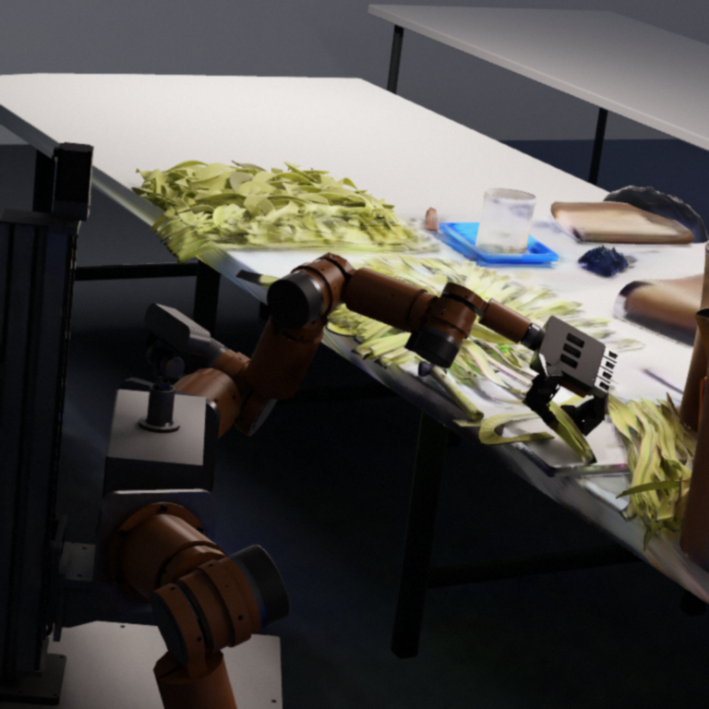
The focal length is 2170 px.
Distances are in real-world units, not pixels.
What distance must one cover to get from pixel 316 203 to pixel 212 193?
0.843 feet

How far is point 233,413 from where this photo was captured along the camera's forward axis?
4102 mm

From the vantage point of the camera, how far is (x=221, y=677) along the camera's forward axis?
3262 mm

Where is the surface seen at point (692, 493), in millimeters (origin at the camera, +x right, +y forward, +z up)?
(569, 3653, -234)

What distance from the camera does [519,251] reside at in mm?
5292

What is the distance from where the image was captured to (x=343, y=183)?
5594 millimetres

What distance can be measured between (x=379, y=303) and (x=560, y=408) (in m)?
0.394

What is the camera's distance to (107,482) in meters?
3.562

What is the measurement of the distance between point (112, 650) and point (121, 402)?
50.6 cm

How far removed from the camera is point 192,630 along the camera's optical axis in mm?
3194

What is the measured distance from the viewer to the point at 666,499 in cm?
372.2

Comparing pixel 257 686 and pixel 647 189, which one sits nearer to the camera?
pixel 257 686

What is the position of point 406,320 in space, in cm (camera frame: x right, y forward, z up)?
(9.5, 397.4, 6.2)

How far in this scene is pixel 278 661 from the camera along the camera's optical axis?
404.1 cm

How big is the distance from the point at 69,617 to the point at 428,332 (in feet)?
2.671

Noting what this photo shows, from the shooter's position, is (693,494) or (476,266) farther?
(476,266)

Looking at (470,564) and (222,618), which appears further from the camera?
(470,564)

